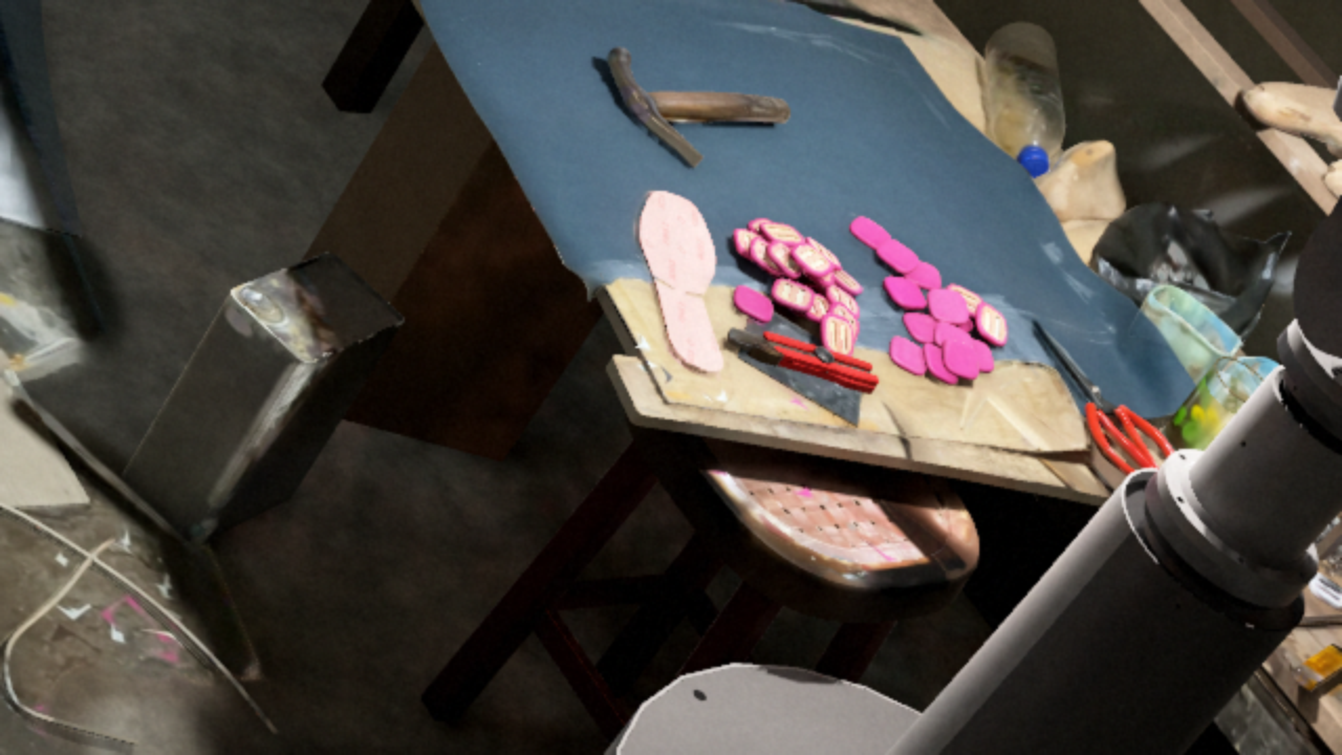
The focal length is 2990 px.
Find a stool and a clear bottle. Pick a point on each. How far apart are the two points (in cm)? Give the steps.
Stool: at (921, 550), depth ≈ 261.5 cm
Clear bottle: at (1015, 105), depth ≈ 316.3 cm
Difference in the image plane ≈ 46.2 cm
Depth difference = 316.3 − 261.5 = 54.8 cm
Total distance = √(difference in the image plane² + depth difference²) = √(46.2² + 54.8²) = 71.7 cm
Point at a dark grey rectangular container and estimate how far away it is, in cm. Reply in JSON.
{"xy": [219, 458], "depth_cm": 277.6}
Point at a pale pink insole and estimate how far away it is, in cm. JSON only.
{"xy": [667, 221], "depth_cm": 268.8}
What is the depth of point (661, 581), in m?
2.857
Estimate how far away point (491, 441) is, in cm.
316.6
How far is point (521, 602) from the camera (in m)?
2.736
